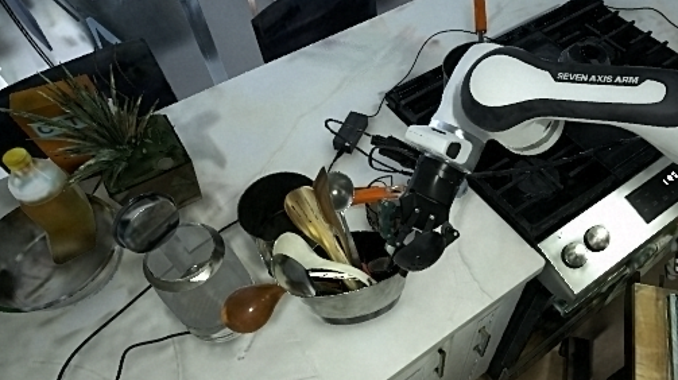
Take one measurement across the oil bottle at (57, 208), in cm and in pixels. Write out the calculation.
Physical size ≈ 23.4 cm
Endpoints: (20, 148), (85, 253)
Size in pixels = sqrt((85 - 20)^2 + (253 - 148)^2) = 123 px
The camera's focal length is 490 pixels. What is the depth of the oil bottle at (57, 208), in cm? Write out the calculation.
Depth = focal length * physical size / size in pixels = 490 * 23.4 / 123 = 93.2 cm
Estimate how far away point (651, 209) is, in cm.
111.4
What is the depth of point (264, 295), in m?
0.783
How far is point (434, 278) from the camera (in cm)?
101.0
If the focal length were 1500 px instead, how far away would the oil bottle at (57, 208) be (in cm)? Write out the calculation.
Depth = focal length * physical size / size in pixels = 1500 * 23.4 / 123 = 285.4 cm
